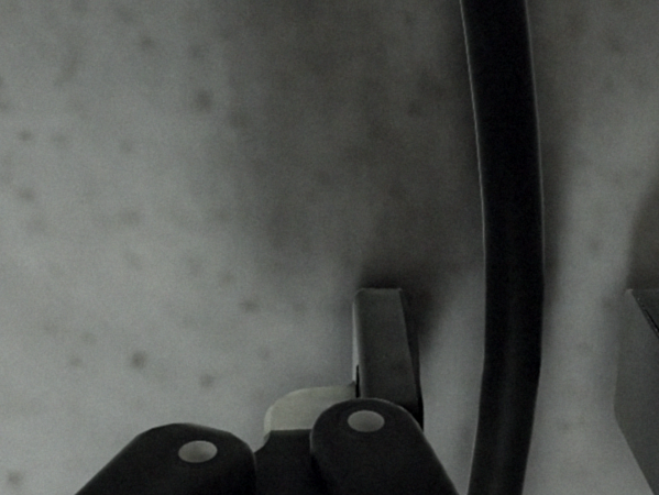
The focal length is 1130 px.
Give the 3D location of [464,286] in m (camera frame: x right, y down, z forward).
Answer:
(0.021, 0.006, 0.173)

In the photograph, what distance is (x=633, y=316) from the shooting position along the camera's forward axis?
164mm

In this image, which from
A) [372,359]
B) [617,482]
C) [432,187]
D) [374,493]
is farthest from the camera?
[617,482]

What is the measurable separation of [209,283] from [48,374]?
26 millimetres

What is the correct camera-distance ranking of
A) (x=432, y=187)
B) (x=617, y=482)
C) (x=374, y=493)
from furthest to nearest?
(x=617, y=482) > (x=432, y=187) > (x=374, y=493)

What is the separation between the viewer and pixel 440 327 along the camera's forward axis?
0.175 metres

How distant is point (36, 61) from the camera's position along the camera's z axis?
14.6 cm

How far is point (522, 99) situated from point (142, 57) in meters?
0.050

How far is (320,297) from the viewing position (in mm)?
169

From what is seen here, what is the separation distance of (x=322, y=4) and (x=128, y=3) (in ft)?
0.085

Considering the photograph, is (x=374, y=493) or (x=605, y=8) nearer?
(x=374, y=493)

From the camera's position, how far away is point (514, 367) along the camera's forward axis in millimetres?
156

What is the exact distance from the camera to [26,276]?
157 millimetres

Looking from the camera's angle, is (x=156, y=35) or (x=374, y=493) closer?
(x=374, y=493)

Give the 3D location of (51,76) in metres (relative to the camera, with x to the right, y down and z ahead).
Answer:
(-0.036, -0.022, 0.148)

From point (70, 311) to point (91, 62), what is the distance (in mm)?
36

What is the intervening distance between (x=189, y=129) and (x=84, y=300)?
29 millimetres

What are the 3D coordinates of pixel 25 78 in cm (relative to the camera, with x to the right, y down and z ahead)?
(-4.0, -2.2, 14.7)

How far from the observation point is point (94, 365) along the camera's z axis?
0.540ft

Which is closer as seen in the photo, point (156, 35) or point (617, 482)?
point (156, 35)

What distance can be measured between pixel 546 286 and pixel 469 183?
0.023 m

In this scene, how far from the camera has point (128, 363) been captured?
0.166m

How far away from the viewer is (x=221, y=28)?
0.493ft
